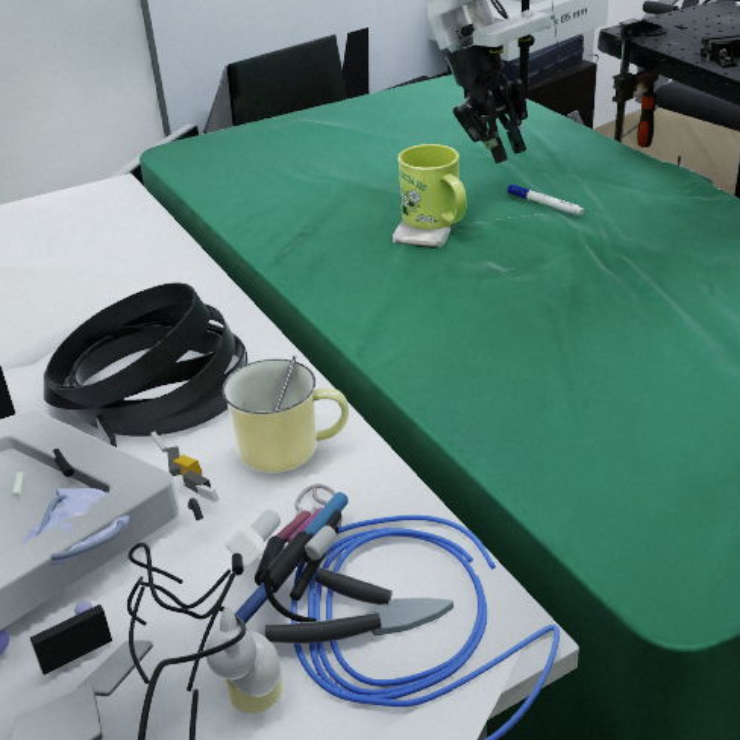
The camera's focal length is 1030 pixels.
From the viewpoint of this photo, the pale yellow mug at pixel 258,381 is 44.2 inches away.
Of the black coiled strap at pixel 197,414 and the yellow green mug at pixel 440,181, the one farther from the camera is the yellow green mug.
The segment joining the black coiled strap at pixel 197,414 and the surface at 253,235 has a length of 16.0 inches.
